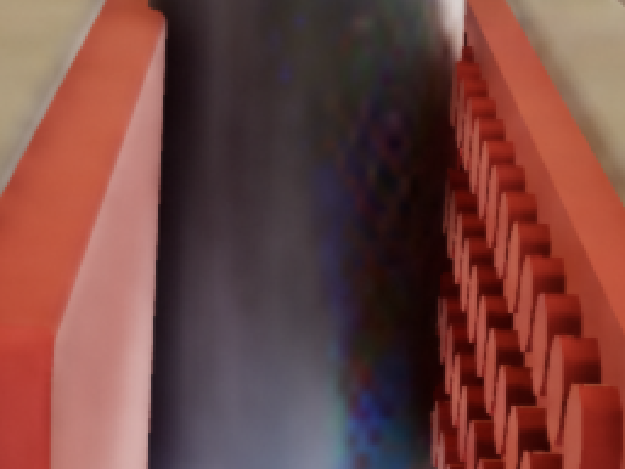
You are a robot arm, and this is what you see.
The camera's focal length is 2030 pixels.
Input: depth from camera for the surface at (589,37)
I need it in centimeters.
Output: 8.8 cm
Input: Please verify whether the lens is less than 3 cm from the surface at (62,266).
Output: no
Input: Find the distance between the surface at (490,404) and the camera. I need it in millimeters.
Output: 72 mm
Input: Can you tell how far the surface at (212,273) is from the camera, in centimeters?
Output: 9.2 cm
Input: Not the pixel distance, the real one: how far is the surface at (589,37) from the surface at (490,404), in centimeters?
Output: 2.2 cm
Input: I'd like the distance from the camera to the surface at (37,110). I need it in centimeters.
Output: 7.0 cm
